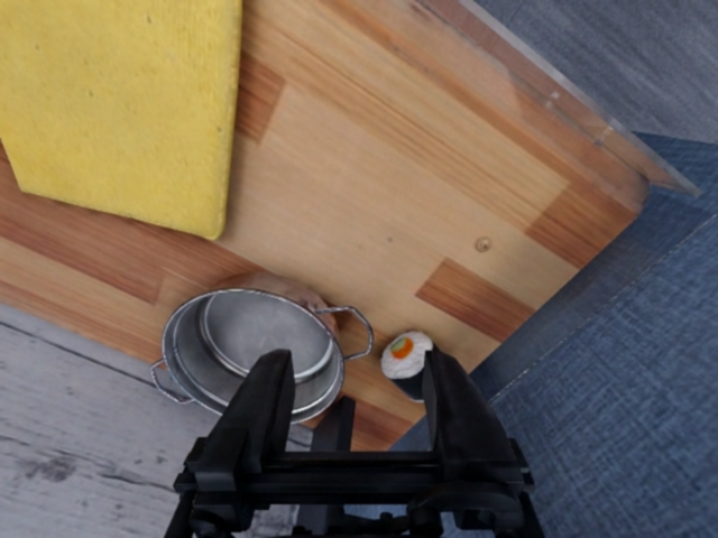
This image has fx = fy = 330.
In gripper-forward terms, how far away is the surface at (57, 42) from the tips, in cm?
5.5 cm
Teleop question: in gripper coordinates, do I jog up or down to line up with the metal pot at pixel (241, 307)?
Down
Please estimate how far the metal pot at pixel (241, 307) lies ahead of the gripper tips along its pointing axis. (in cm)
6.3 cm
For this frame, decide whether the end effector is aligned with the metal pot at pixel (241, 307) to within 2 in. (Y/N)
N
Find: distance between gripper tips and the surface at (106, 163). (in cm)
14.9 cm
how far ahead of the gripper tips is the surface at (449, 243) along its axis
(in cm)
5.9 cm
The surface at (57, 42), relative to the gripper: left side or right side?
Left
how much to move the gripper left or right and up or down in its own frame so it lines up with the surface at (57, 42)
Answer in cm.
11.9 cm left, 12.0 cm up
